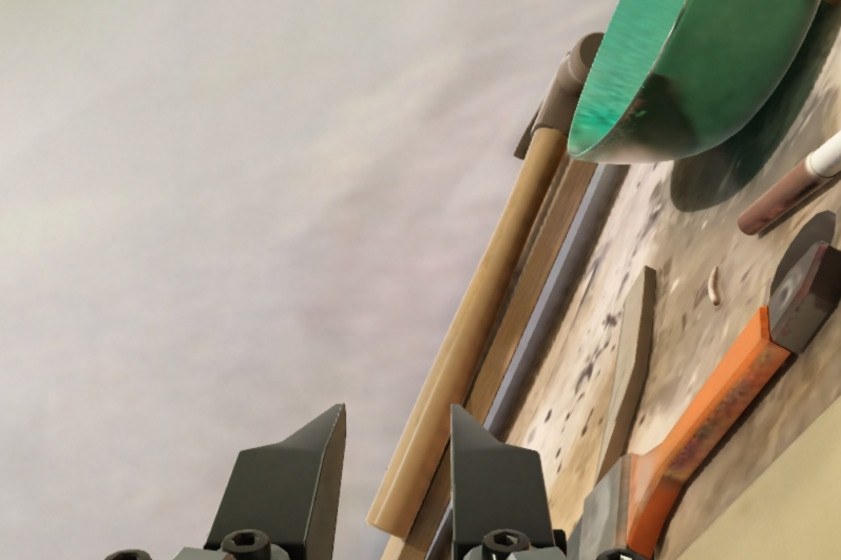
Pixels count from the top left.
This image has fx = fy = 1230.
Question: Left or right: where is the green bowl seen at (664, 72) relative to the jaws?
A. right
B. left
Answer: A. right

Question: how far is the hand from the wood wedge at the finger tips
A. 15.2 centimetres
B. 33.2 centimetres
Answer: B. 33.2 centimetres

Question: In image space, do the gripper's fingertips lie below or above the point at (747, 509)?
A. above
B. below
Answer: A. above

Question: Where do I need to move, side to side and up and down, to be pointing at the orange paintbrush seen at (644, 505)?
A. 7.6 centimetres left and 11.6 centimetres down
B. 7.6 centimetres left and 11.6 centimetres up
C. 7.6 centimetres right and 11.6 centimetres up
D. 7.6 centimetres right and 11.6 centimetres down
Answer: D. 7.6 centimetres right and 11.6 centimetres down

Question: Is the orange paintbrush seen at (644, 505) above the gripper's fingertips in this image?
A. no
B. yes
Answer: A. no

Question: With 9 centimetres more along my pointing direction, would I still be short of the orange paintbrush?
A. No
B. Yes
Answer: B. Yes

